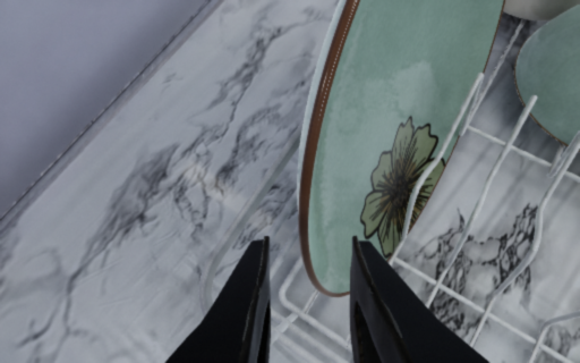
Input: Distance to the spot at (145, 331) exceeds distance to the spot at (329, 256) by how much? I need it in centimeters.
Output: By about 8.4 centimeters.
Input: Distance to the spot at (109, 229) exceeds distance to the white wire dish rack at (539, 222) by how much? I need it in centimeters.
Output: By about 10.7 centimeters.
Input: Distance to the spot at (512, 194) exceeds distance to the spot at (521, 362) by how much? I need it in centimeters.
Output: By about 3.6 centimeters.
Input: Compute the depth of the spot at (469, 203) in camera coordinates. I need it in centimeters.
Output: Depth: 26.1 centimeters.
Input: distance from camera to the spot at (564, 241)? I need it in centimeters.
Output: That's 24.7 centimeters.
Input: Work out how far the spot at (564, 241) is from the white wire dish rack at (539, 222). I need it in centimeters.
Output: Somewhere around 10.6 centimeters.
